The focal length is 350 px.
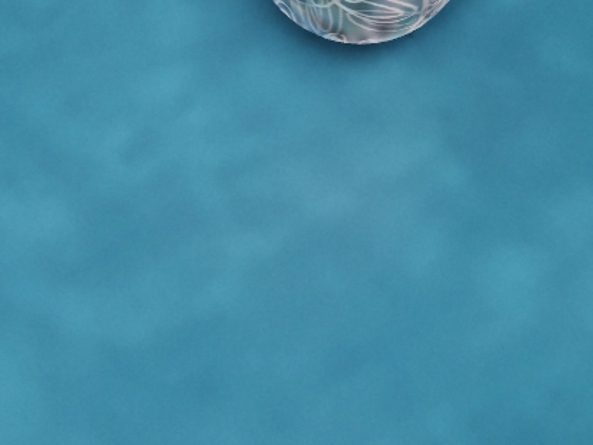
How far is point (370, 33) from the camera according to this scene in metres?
0.07

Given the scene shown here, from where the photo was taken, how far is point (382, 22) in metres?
0.06

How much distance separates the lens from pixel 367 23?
64 millimetres

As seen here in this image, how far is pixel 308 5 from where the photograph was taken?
0.203 ft
